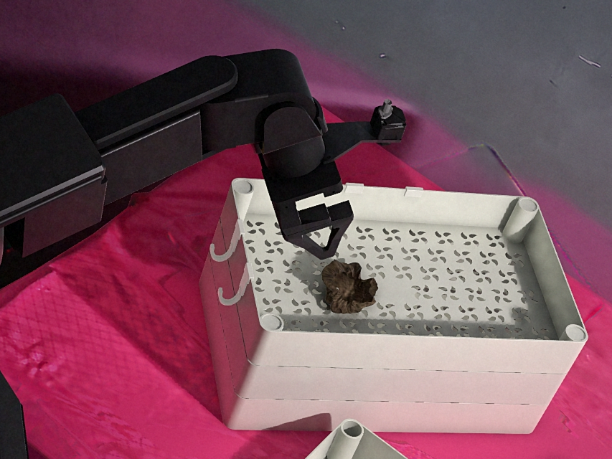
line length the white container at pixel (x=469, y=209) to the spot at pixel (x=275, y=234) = 23 cm.
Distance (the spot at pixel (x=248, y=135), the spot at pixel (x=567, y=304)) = 47 cm.
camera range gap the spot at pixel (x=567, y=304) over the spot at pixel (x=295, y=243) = 22 cm.
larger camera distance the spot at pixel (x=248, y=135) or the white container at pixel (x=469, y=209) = The white container at pixel (x=469, y=209).
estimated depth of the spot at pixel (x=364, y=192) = 172 cm.
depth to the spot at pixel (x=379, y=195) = 173 cm.
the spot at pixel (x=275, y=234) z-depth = 170 cm.
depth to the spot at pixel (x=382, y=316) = 166 cm.
